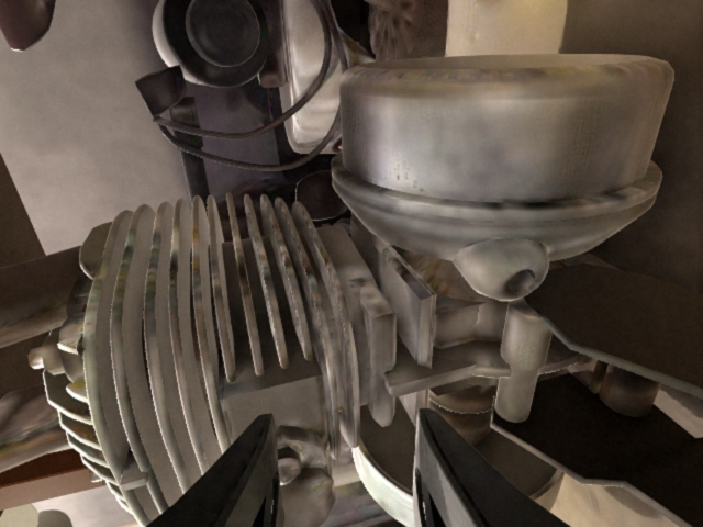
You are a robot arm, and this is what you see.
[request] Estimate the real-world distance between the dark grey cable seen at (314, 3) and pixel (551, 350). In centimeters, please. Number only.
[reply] 47.9
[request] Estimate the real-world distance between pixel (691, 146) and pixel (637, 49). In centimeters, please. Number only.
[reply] 5.0
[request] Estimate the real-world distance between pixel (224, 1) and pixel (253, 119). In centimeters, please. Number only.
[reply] 39.8
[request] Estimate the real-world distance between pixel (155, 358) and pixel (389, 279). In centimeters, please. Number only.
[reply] 9.7
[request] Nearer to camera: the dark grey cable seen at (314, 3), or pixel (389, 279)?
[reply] pixel (389, 279)
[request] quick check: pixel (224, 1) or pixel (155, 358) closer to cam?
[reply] pixel (155, 358)
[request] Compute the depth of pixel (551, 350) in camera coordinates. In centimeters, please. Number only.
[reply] 17.0
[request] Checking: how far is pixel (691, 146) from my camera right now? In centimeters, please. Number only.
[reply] 16.1
